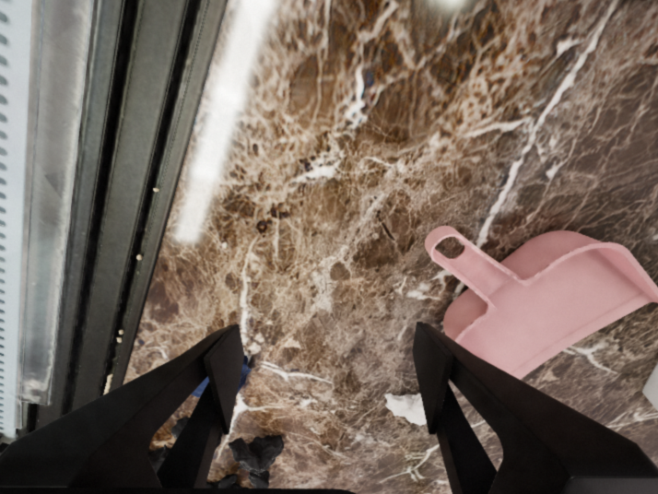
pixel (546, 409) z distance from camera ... 7.0 centimetres.
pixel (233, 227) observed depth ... 21.7 centimetres.
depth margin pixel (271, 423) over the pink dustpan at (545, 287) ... 8.6 centimetres.
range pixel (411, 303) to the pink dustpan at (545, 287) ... 10.4 centimetres.
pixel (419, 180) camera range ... 20.0 centimetres.
